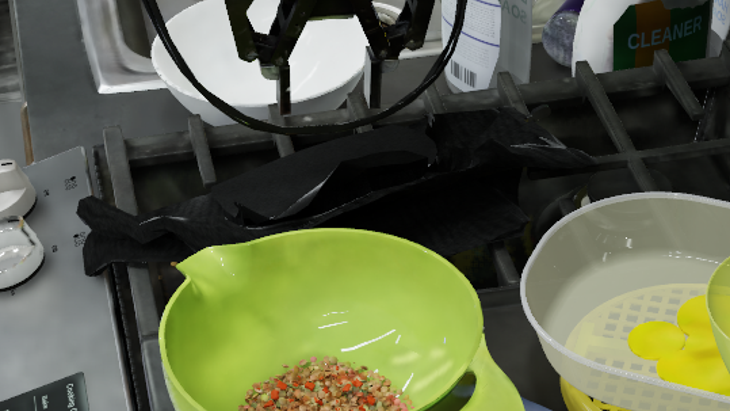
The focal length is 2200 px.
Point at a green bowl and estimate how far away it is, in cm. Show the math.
Location: (432, 320)
Endpoints: (159, 352), (488, 352)
Size in pixels = 488 - 159 = 329 px
Real size ≈ 19.3 cm
Depth = focal length · real size / size in pixels = 2200 · 19.3 / 329 = 129.1 cm
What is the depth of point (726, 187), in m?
1.58
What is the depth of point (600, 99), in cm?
157.4
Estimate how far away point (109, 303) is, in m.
1.46
